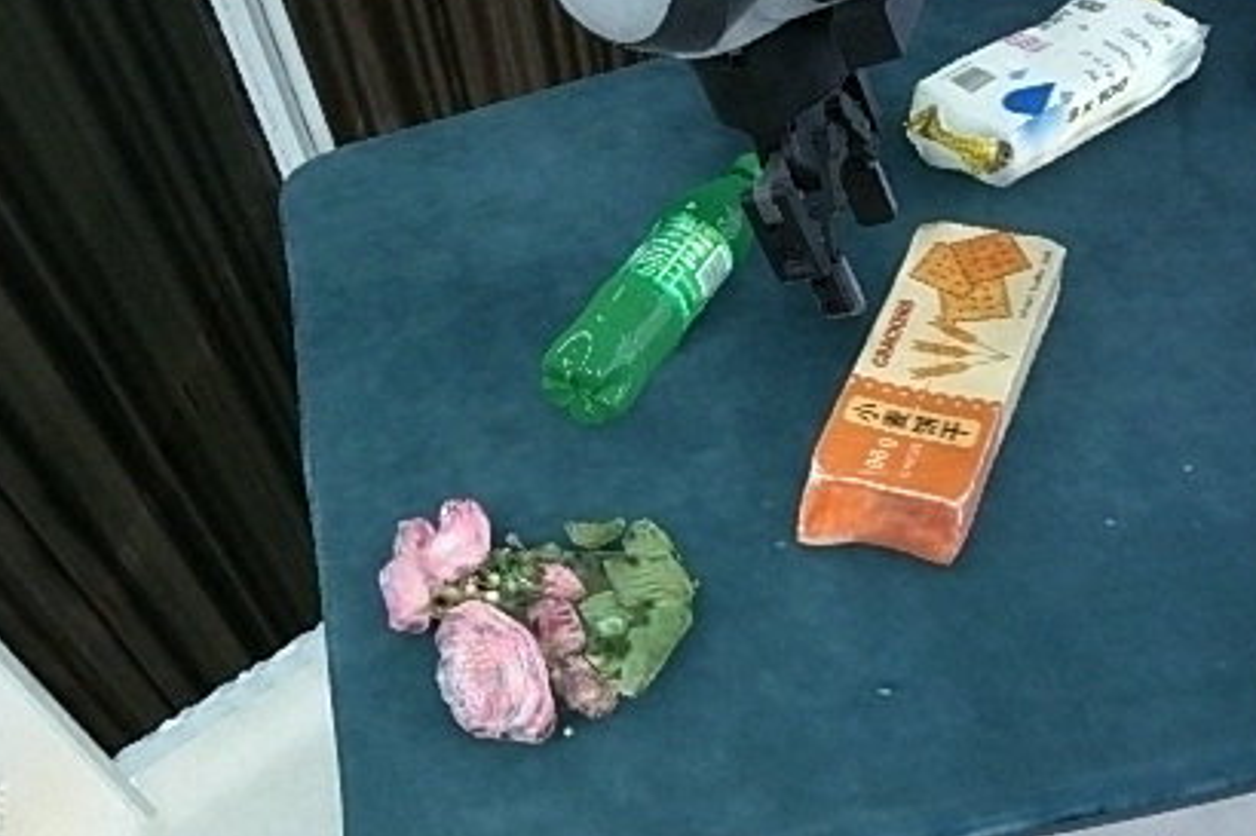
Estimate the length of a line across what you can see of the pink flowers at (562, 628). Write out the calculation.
Physical span: about 16.5 cm
Endpoints: (389, 609), (676, 642)
Apparent span = sqrt((676 - 389)^2 + (642 - 609)^2) = 289 px
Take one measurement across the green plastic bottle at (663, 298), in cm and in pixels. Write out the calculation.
Physical span: about 5.6 cm
Endpoints: (624, 266), (690, 321)
Apparent span = sqrt((690 - 624)^2 + (321 - 266)^2) = 86 px
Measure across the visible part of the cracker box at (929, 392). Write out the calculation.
Physical span: about 9.0 cm
Endpoints: (855, 364), (1007, 422)
Apparent span = sqrt((1007 - 855)^2 + (422 - 364)^2) = 163 px
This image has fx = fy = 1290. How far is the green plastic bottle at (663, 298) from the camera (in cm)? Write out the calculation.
Depth = focal length * physical span / apparent span = 1290 * 5.6 / 86 = 84.0 cm
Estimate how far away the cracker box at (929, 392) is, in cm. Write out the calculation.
Depth = focal length * physical span / apparent span = 1290 * 9.0 / 163 = 71.2 cm
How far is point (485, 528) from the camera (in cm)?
73.2
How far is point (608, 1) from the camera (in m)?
0.473
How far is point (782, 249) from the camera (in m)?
0.658
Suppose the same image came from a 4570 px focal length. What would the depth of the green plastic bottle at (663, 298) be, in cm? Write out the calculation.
Depth = focal length * physical span / apparent span = 4570 * 5.6 / 86 = 297.6 cm
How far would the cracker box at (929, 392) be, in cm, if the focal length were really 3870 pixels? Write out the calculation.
Depth = focal length * physical span / apparent span = 3870 * 9.0 / 163 = 213.7 cm
